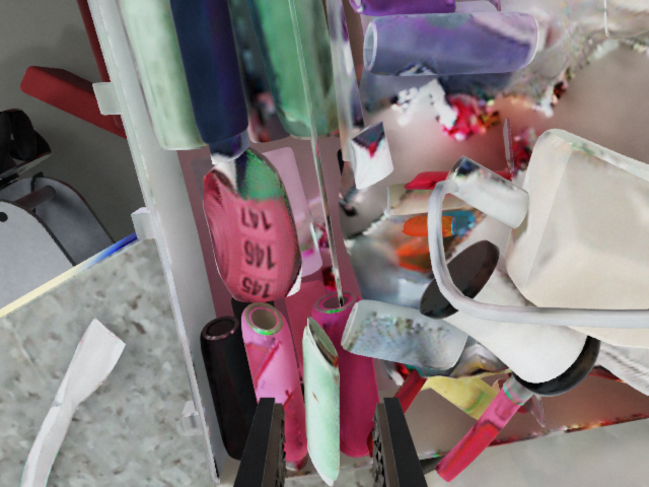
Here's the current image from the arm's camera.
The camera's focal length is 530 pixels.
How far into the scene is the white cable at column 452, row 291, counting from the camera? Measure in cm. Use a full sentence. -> From the lens, the white cable at column 452, row 291 is about 11.4 cm away.
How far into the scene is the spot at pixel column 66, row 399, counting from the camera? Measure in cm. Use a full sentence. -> From the lens, the spot at pixel column 66, row 399 is about 21.9 cm away.
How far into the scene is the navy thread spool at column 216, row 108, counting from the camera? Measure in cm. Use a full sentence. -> From the lens, the navy thread spool at column 216, row 108 is about 14.4 cm away.
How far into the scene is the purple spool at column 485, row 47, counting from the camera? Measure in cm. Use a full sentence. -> From the lens, the purple spool at column 485, row 47 is about 13.6 cm away.
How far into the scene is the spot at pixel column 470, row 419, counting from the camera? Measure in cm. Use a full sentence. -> From the lens, the spot at pixel column 470, row 419 is about 19.7 cm away.
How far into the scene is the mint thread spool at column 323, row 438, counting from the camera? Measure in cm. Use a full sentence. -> From the lens, the mint thread spool at column 323, row 438 is about 16.4 cm away.
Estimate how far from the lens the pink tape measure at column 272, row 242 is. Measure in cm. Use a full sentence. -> Along the camera's viewing axis, the pink tape measure at column 272, row 242 is 15.1 cm out.
